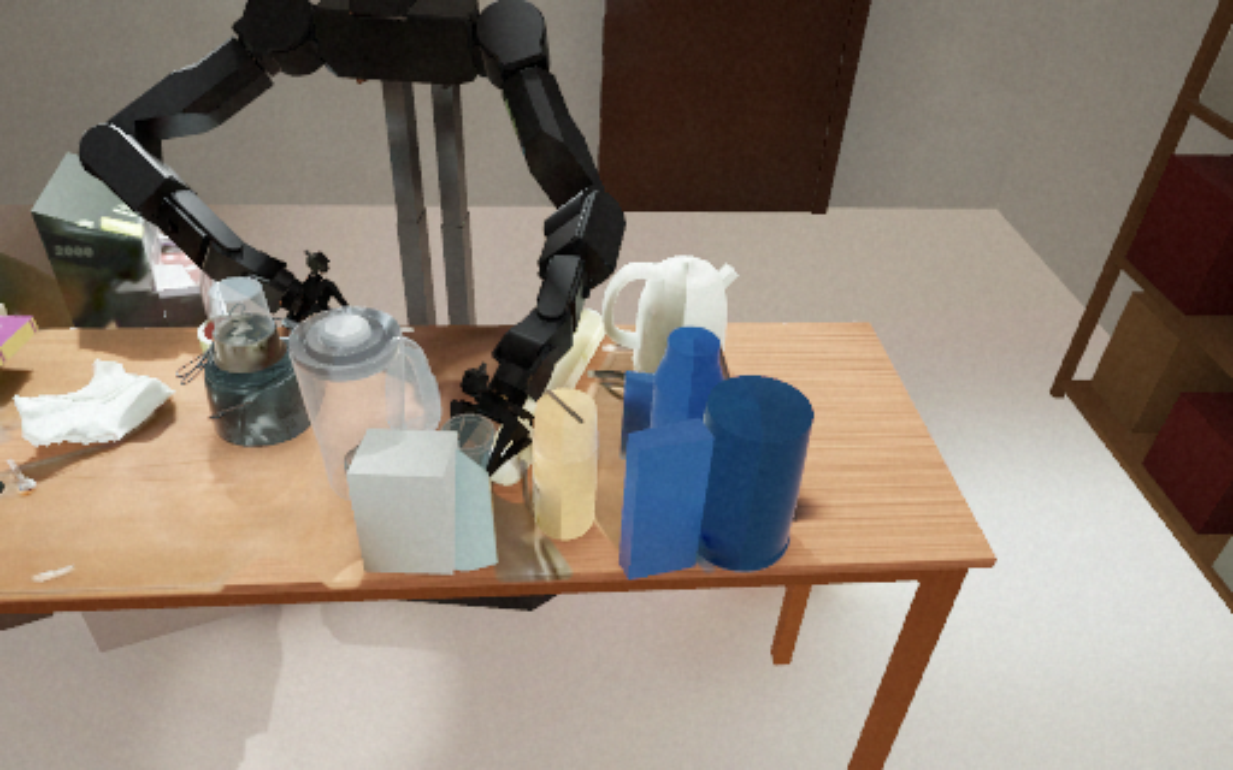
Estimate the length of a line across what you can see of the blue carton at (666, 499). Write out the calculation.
Physical span ≈ 10.4 cm
Opposite edges: (624, 496), (705, 502)
Span in pixels = √((705 − 624)² + (502 − 496)²) = 81 px
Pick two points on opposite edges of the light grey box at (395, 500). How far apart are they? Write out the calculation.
Physical span ≈ 12.3 cm
Opposite edges: (351, 500), (454, 502)
Span in pixels = √((454 − 351)² + (502 − 500)²) = 103 px
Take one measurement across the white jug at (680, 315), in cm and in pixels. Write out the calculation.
Physical span ≈ 19.9 cm
Opposite edges: (602, 315), (726, 315)
Span in pixels = 726 − 602 = 124 px
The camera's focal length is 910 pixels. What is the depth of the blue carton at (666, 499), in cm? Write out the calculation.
Depth = focal length × physical span ÷ span in pixels = 910 × 10.4 ÷ 81 = 116.8 cm
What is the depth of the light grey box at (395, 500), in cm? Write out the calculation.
Depth = focal length × physical span ÷ span in pixels = 910 × 12.3 ÷ 103 = 108.7 cm
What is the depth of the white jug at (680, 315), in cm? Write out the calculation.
Depth = focal length × physical span ÷ span in pixels = 910 × 19.9 ÷ 124 = 146.0 cm
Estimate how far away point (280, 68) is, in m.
1.588
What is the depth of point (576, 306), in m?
1.323
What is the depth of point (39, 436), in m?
1.278
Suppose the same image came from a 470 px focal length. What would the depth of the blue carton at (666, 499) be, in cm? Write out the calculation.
Depth = focal length × physical span ÷ span in pixels = 470 × 10.4 ÷ 81 = 60.3 cm
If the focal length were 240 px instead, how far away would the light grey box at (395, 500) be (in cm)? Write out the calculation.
Depth = focal length × physical span ÷ span in pixels = 240 × 12.3 ÷ 103 = 28.7 cm
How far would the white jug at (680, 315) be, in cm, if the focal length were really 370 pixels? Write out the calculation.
Depth = focal length × physical span ÷ span in pixels = 370 × 19.9 ÷ 124 = 59.4 cm
